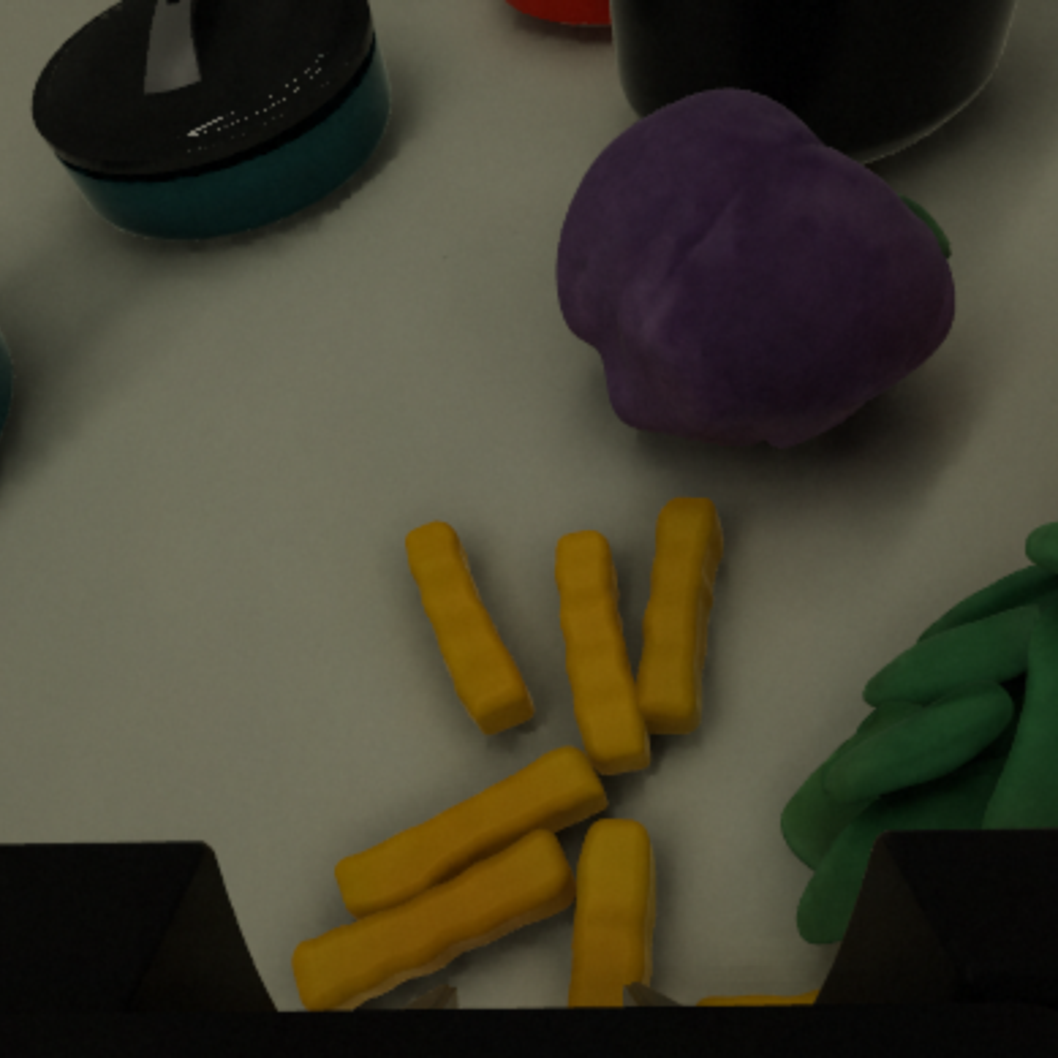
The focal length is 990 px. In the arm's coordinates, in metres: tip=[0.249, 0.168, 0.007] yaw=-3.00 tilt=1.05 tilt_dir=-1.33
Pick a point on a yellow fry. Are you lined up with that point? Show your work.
Yellow fry: pixel (629, 923)
Spot straight below the gripper: (563, 1031)
Offset right in the image ≈ 0.013 m
Offset up in the image ≈ 0.015 m
Image right, in the arm's axes = (cos(yaw), sin(yaw)) = (cos(-3.00), sin(-3.00)) = (-0.990, -0.141)
Image up, in the arm's axes = (-sin(yaw), cos(yaw)) = (0.141, -0.990)
Move = offset right × image right + offset up × image up = 0.013 × (-0.990, -0.141) + 0.015 × (0.141, -0.990) = (-0.011, -0.017) m
Target = tip + move = (0.249, 0.168) + (-0.011, -0.017) = (0.238, 0.151) m
Distance to move = √((-0.011)² + (-0.017)²) = 0.02025 m
Lined up (within 0.02 m)? 0.02025 ≥ 0.02, so no
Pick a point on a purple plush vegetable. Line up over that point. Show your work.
Purple plush vegetable: pixel (670, 240)
Spot straight below the gripper: (563, 1031)
Offset right in the image ≈ 0.034 m
Offset up in the image ≈ 0.133 m
Image right, in the arm's axes = (cos(yaw), sin(yaw)) = (cos(-3.00), sin(-3.00)) = (-0.990, -0.141)
Image up, in the arm's axes = (-sin(yaw), cos(yaw)) = (0.141, -0.990)
Move = offset right × image right + offset up × image up = 0.034 × (-0.990, -0.141) + 0.133 × (0.141, -0.990) = (-0.015, -0.136) m
Target = tip + move = (0.249, 0.168) + (-0.015, -0.136) = (0.234, 0.032) m
Distance to move = √((-0.015)² + (-0.136)²) = 0.137 m
Already lined up (within 0.02 m)? 0.137 ≥ 0.02, so no
